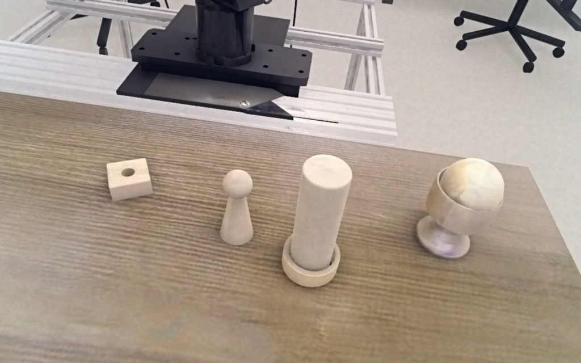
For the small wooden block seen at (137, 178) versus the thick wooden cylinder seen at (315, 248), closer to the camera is the thick wooden cylinder.
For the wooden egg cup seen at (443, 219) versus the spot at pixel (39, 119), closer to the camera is the wooden egg cup seen at (443, 219).
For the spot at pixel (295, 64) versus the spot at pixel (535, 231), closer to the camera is the spot at pixel (535, 231).
